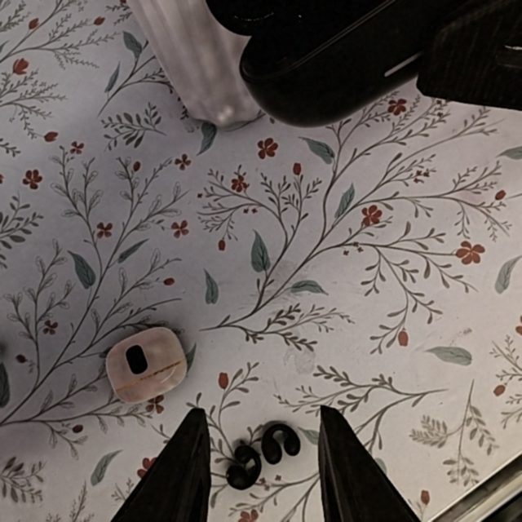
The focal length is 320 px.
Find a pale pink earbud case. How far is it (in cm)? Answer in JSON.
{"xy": [134, 365], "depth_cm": 21.9}
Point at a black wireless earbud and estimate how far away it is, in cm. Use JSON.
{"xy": [272, 446], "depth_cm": 21.4}
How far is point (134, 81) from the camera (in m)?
0.271
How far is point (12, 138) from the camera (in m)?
0.275
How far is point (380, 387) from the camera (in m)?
0.226
